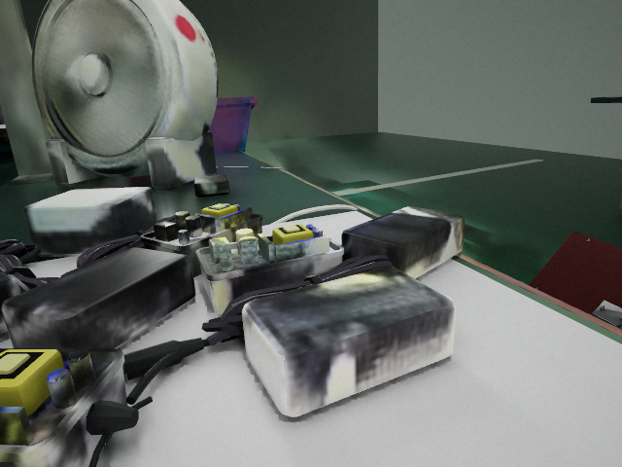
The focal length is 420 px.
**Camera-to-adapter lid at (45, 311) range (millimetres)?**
154

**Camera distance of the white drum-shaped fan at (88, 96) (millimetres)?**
490

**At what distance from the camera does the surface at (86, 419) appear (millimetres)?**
113

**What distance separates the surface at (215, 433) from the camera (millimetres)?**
126

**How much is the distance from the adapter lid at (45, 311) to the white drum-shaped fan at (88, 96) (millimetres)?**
418

